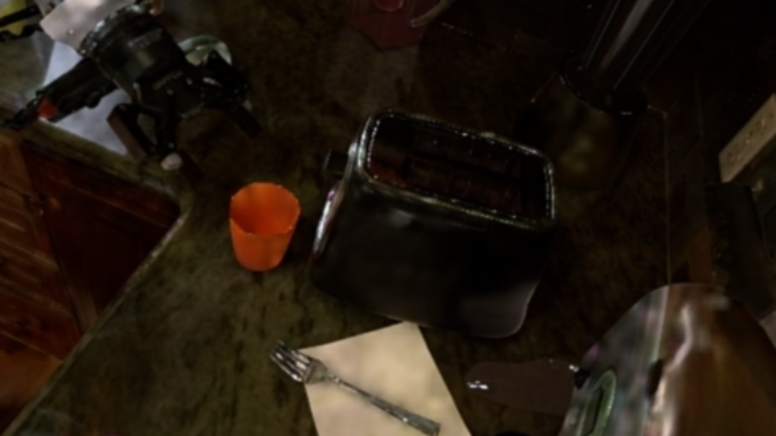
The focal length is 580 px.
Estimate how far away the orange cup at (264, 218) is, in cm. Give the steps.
True size: about 10.0 cm
Edge pixels: (264, 183), (264, 270)
Size in pixels = 270 - 183 = 87 px
Depth = focal length * true size / size in pixels = 580 * 10.0 / 87 = 66.7 cm
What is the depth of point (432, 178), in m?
0.632
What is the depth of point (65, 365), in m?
0.562
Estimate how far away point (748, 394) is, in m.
0.300
